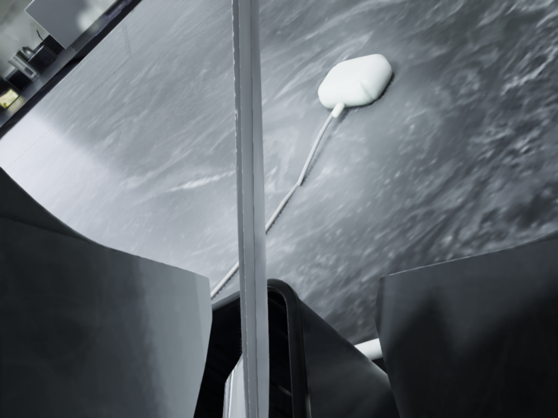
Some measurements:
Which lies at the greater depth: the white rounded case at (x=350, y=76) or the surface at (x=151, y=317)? The white rounded case at (x=350, y=76).
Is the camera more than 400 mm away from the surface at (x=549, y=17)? No.
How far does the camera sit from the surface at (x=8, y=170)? 1163 mm.
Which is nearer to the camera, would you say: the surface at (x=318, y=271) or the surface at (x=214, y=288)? The surface at (x=318, y=271).
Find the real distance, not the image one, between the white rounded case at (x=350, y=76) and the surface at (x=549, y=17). 134 mm.
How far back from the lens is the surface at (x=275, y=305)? 156 mm.
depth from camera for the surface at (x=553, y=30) 316 mm.
